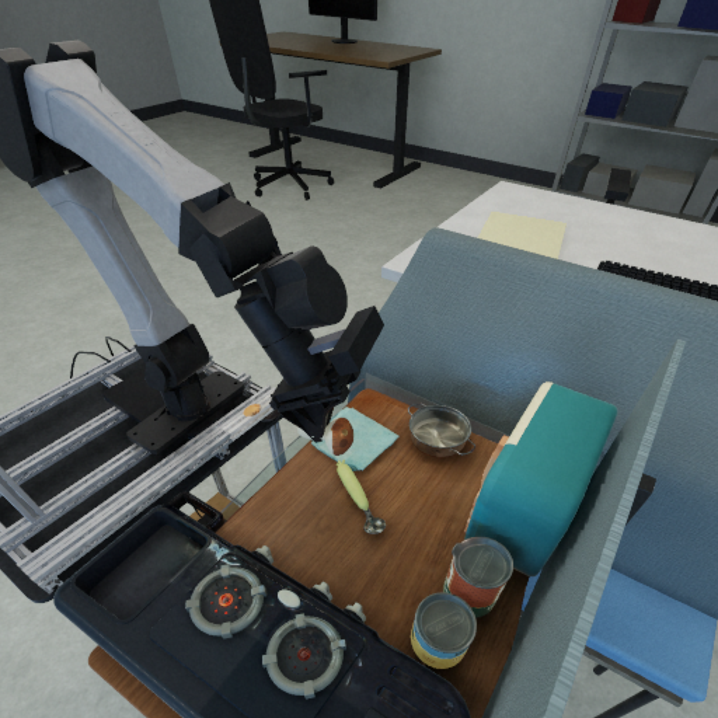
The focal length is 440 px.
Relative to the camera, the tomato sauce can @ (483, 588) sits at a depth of 42.0 centimetres.
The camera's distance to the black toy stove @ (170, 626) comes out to 42.2 centimetres.
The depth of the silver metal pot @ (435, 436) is 72.4 centimetres.
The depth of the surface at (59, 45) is 52.7 centimetres.
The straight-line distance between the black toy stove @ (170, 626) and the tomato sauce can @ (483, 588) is 33.9 centimetres.
